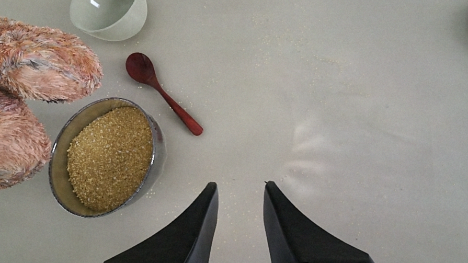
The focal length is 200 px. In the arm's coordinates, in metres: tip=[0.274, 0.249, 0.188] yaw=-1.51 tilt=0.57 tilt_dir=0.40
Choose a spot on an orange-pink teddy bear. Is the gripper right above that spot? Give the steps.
Orange-pink teddy bear: at (49, 70)
Spot straight below the gripper: (264, 185)
Error right in the picture ~ -0.134 m
Error up in the picture ~ 0.084 m
Picture right, in the arm's axes = (cos(yaw), sin(yaw)) = (cos(-1.51), sin(-1.51)) = (0.061, -0.998)
Picture up, in the arm's axes = (-sin(yaw), cos(yaw)) = (0.998, 0.061)
Move = error right * picture right + error up * picture up = -0.134 * (0.061, -0.998) + 0.084 * (0.998, 0.061) = (0.076, 0.139) m
Goal = tip + move = (0.274, 0.249) + (0.076, 0.139) = (0.350, 0.388) m
Length of the move = sqrt(0.076**2 + 0.139**2) = 0.158 m
Lined up (within 0.02 m)? 0.158 >= 0.02, so no
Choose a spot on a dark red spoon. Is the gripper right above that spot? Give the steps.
Dark red spoon: at (139, 69)
Spot straight below the gripper: (264, 185)
Error right in the picture ~ -0.202 m
Error up in the picture ~ 0.183 m
Picture right, in the arm's axes = (cos(yaw), sin(yaw)) = (cos(-1.51), sin(-1.51)) = (0.061, -0.998)
Picture up, in the arm's axes = (-sin(yaw), cos(yaw)) = (0.998, 0.061)
Move = error right * picture right + error up * picture up = -0.202 * (0.061, -0.998) + 0.183 * (0.998, 0.061) = (0.170, 0.213) m
Goal = tip + move = (0.274, 0.249) + (0.170, 0.213) = (0.444, 0.462) m
Length of the move = sqrt(0.170**2 + 0.213**2) = 0.273 m
Lined up (within 0.02 m)? 0.273 >= 0.02, so no
